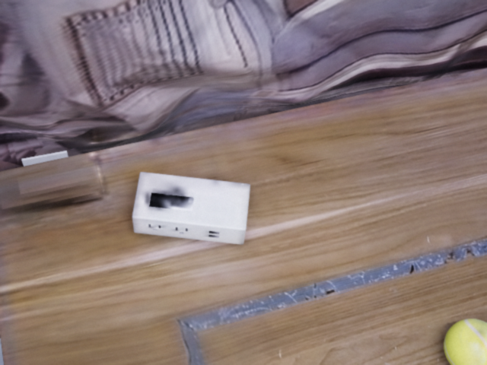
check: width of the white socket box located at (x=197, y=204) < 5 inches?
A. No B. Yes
B
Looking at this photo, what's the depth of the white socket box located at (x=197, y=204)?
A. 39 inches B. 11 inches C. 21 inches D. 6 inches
A
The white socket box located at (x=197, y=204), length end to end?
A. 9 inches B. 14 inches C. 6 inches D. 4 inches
C
